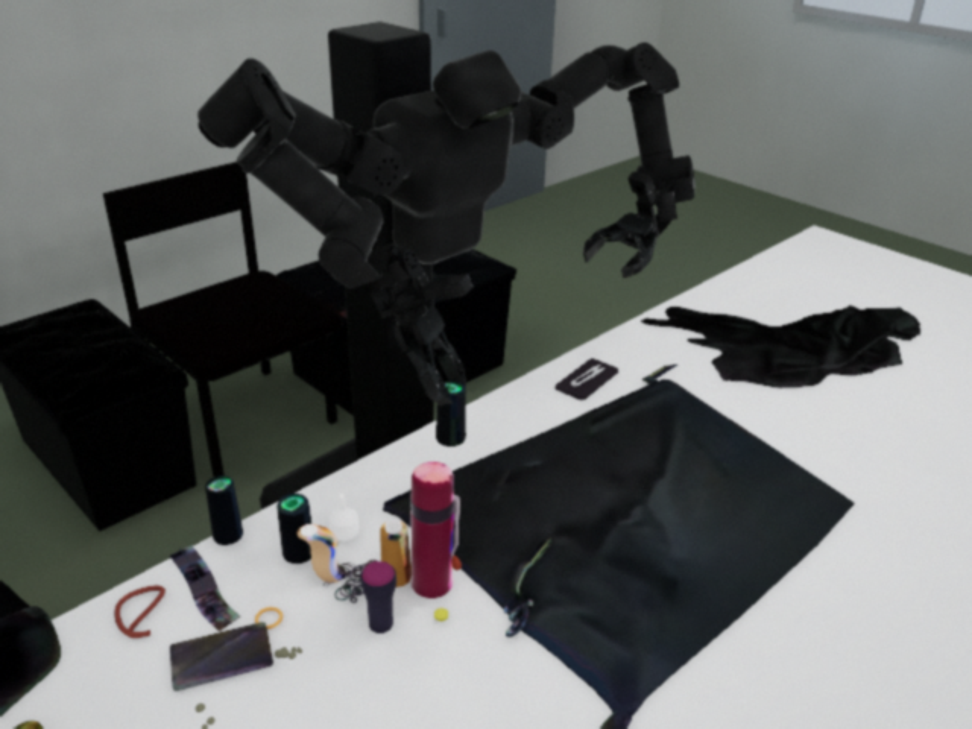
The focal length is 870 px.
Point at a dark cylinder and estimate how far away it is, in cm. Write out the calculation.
Pixel: (450, 430)
Edges: (451, 379), (451, 446)
Size in the image = 446 - 379 = 67 px
True size ≈ 12.1 cm
Depth = focal length × true size / size in the image = 870 × 12.1 / 67 = 157.1 cm
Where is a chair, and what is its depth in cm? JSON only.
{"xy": [240, 313], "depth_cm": 281.2}
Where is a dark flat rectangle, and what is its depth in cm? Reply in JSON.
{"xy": [186, 656], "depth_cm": 129.0}
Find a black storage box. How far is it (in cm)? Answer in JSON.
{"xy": [116, 450], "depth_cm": 249.3}
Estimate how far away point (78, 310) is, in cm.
283.9
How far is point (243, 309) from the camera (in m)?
2.839
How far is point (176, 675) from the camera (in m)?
1.263
